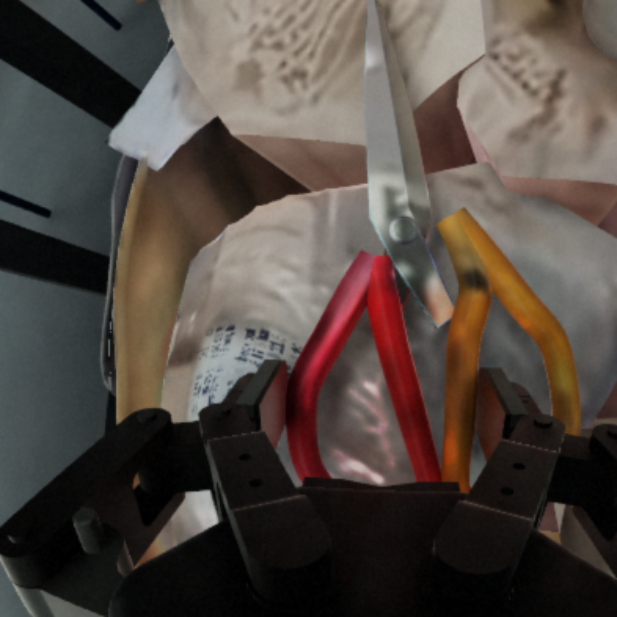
Work out whether the surface at 489,332 or the surface at 7,493 is the more distant one.

surface at 7,493

Work out whether the surface at 69,372 or the surface at 151,204 is the more distant one.

surface at 69,372

Give the 3D distance separating the surface at 151,204 and the surface at 358,228. Report lengths in cm. Number only.

10.7

Is the surface at 240,292 less than 10 cm away from where the picture was taken?

nope

